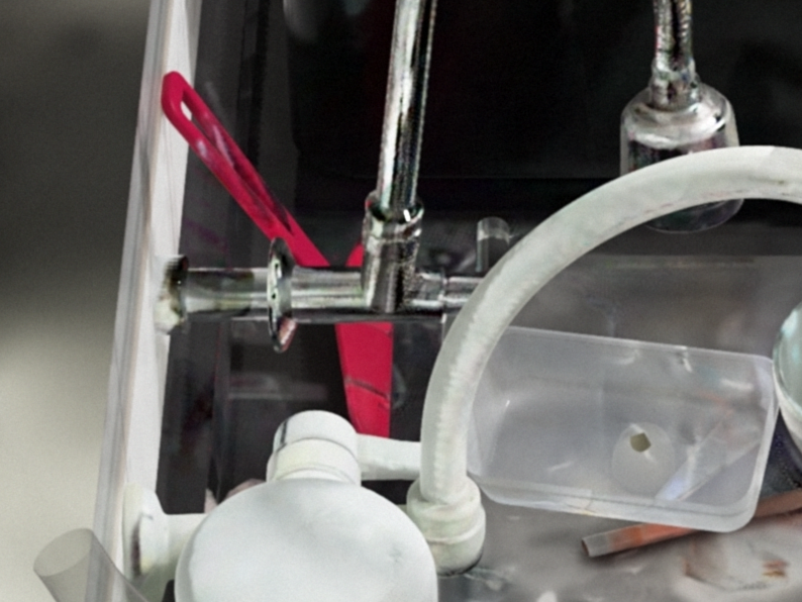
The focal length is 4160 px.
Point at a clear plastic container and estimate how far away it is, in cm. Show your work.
Position in the image: (577, 458)
Endpoints: (611, 516), (633, 340)
Size in pixels = sqrt((633 - 611)**2 + (516 - 340)**2) = 177 px
True size ~ 9.0 cm
Distance = focal length * true size / size in pixels = 4160 * 9.0 / 177 = 211.5 cm
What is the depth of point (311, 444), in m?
1.747
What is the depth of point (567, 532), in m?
2.100
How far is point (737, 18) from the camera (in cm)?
200.9
